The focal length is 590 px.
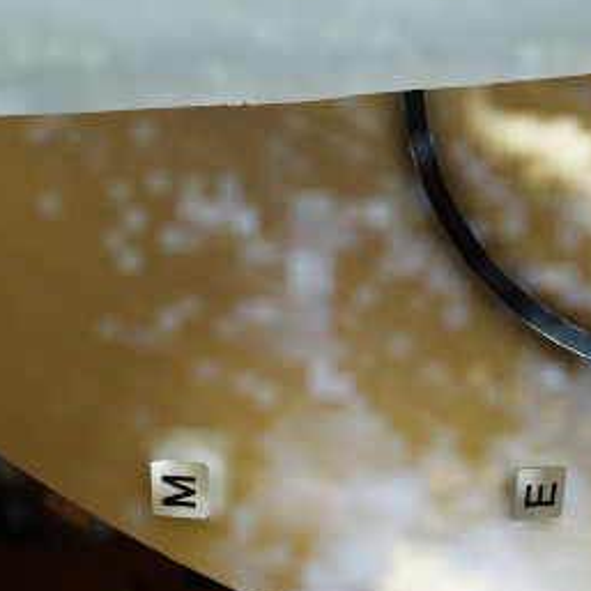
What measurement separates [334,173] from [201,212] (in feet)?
0.15

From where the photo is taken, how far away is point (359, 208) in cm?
18.5

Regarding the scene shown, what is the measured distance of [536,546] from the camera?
18.2 cm

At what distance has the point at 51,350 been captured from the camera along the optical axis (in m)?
0.19

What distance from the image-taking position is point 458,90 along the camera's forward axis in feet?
0.60

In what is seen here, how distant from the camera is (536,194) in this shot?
0.18 meters

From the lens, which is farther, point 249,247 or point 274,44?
point 249,247

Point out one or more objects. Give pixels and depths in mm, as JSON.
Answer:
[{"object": "black cable", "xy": [557, 334], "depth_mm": 173}]

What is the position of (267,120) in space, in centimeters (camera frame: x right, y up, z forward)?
(-0.9, 5.7, 18.6)

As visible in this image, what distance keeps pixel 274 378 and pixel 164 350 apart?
1.44 inches

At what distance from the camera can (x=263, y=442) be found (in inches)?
7.29

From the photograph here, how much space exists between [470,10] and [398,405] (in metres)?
0.17

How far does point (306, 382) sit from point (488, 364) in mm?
59

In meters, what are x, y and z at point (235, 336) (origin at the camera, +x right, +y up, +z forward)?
(-0.019, -0.013, 0.186)

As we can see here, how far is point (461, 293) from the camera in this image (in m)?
0.18

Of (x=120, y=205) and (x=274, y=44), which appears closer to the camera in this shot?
(x=274, y=44)

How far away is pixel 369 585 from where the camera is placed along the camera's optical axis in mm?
184
